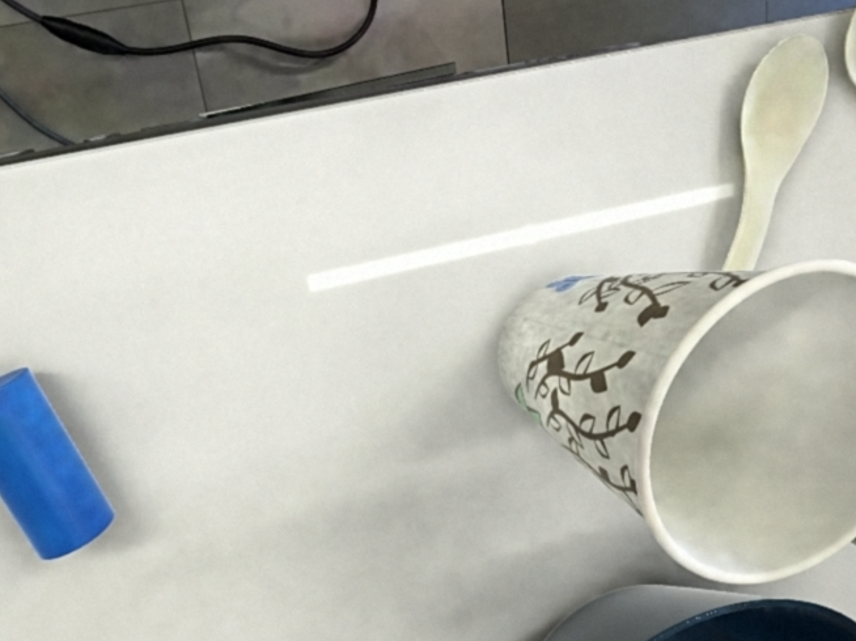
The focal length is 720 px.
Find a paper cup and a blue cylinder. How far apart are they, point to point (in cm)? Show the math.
Paper cup: at (757, 474), depth ~ 23.5 cm
Blue cylinder: at (33, 458), depth ~ 23.5 cm
Difference in the image plane ~ 23.5 cm
Depth difference = 23.5 - 23.5 = 0.0 cm
Straight-line distance = sqrt(difference in the image plane**2 + depth difference**2) = sqrt(23.5**2 + 0.0**2) = 23.5 cm
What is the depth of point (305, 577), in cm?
30.2
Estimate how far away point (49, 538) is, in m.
0.24
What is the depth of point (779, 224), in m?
0.30
